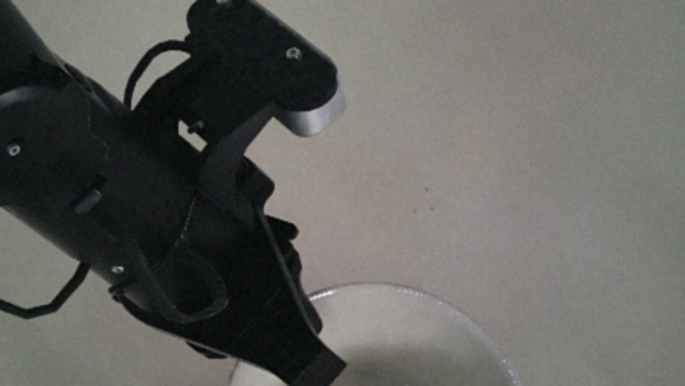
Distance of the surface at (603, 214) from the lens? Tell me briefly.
Looks like 1.45 m.
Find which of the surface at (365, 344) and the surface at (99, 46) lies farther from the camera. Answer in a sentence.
I think the surface at (99, 46).
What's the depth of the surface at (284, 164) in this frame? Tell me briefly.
1.46 m.
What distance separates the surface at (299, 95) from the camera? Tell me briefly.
Around 1.09 m.
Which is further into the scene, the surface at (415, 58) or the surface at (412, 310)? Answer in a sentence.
The surface at (415, 58) is deeper.
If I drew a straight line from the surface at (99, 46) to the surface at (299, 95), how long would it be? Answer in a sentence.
The distance is about 0.41 m.
